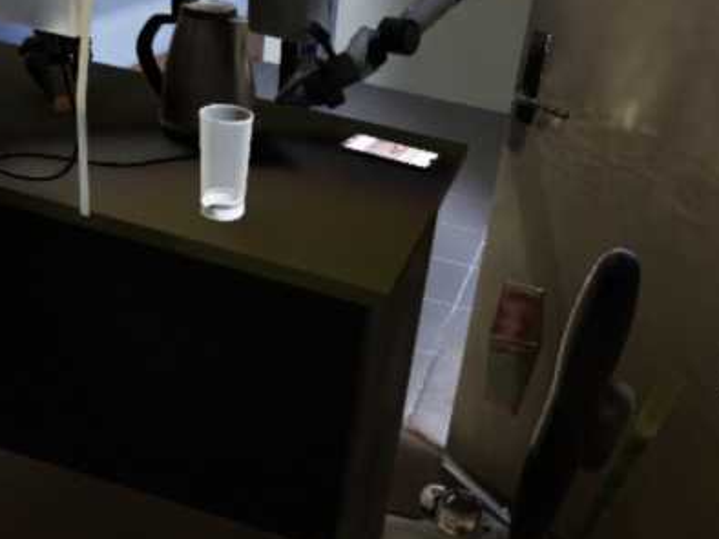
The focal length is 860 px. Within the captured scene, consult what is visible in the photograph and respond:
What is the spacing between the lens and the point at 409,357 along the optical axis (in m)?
1.62

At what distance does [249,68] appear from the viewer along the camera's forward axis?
134.8cm

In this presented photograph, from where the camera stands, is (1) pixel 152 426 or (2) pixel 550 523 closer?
(1) pixel 152 426

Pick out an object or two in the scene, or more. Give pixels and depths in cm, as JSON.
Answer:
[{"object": "long thin stick", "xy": [637, 446], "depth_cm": 109.3}, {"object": "smartphone", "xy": [378, 152], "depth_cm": 141.6}, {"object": "kettle", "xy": [214, 31], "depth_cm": 129.1}, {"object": "clear drinking glass", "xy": [223, 159], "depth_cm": 110.5}]

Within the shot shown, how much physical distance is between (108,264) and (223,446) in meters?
0.32

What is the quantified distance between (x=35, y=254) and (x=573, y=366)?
0.76m

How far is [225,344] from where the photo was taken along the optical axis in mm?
1211

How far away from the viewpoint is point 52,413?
4.518ft

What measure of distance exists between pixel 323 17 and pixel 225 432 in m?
1.04

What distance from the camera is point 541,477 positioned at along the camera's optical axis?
1289 mm

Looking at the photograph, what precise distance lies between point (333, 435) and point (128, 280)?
14.14 inches

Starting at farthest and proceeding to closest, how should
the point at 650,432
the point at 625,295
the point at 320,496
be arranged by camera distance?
the point at 320,496 → the point at 650,432 → the point at 625,295

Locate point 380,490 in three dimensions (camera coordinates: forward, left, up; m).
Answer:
(1.679, -0.042, -0.432)

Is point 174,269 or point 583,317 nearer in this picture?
point 583,317

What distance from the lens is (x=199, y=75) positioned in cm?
130.2

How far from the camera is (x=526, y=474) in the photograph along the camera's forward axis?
52.19 inches

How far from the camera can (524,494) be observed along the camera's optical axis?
53.93 inches

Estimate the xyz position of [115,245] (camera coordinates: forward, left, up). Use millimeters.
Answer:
(1195, 332, 32)
